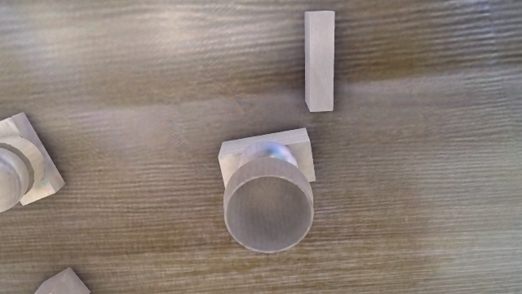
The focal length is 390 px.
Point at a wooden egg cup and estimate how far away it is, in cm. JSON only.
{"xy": [256, 220], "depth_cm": 22.7}
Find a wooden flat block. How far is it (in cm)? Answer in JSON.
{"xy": [325, 51], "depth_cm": 23.4}
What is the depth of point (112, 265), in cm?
32.1
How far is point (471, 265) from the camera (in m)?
0.32
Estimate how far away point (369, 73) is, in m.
0.27
